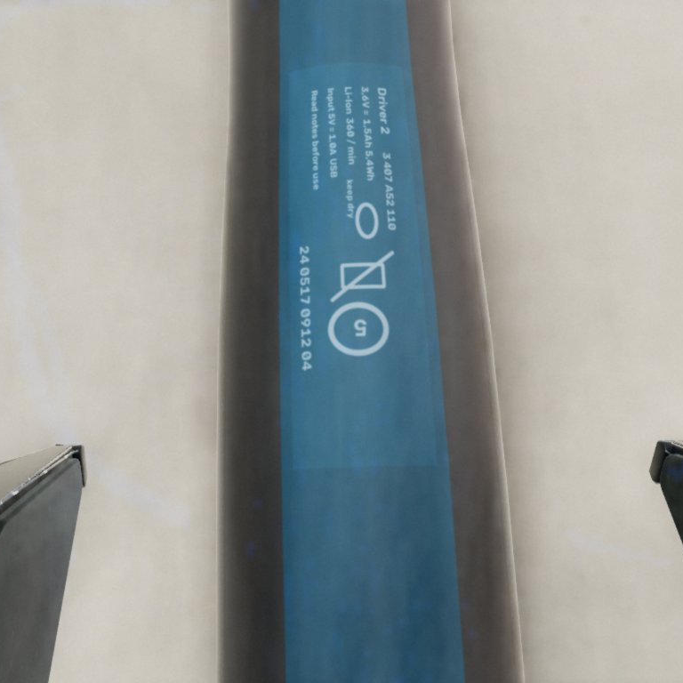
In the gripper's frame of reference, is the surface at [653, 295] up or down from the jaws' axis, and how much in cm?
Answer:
up: 0.2
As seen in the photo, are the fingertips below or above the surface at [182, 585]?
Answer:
above
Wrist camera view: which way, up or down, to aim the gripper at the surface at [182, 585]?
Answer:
down
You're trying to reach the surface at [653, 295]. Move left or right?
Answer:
right
